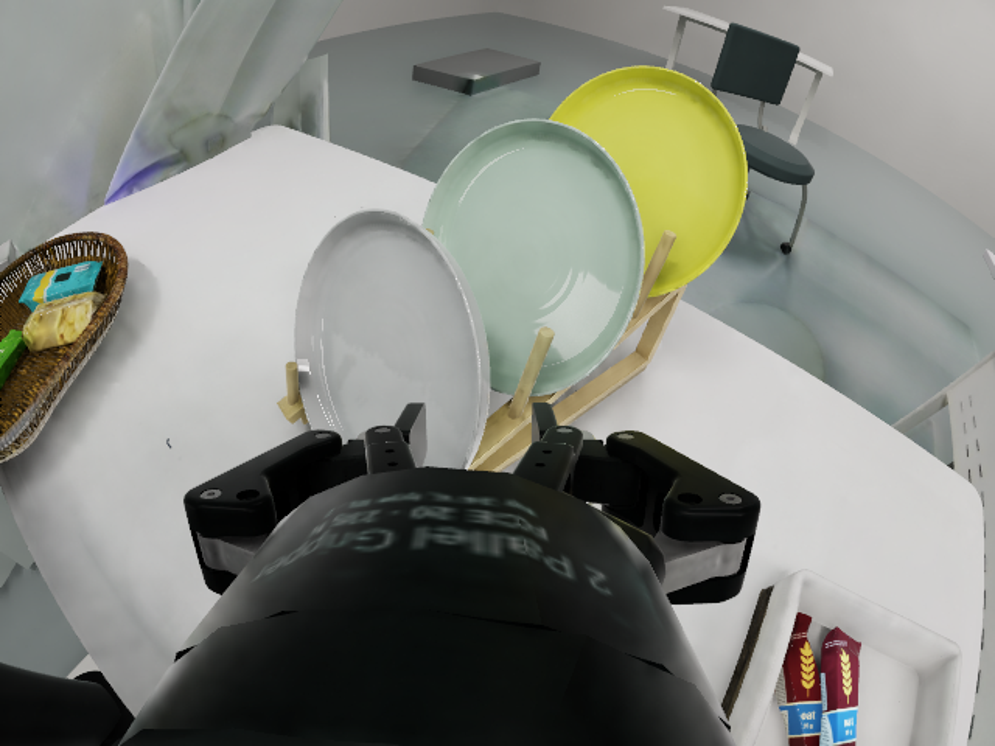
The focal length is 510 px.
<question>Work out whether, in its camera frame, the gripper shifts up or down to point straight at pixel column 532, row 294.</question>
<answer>Up.</answer>
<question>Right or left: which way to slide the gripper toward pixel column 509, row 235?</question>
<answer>Right.</answer>
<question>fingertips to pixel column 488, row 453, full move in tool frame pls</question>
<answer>Right: 0 cm; down: 6 cm; forward: 11 cm.</answer>
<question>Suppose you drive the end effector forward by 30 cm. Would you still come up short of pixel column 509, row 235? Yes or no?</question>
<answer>No.</answer>
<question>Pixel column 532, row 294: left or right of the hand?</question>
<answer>Right.</answer>
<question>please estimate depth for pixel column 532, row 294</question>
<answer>Approximately 33 cm.</answer>
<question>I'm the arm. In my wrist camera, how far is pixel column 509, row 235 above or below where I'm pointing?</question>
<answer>Up: 8 cm.</answer>
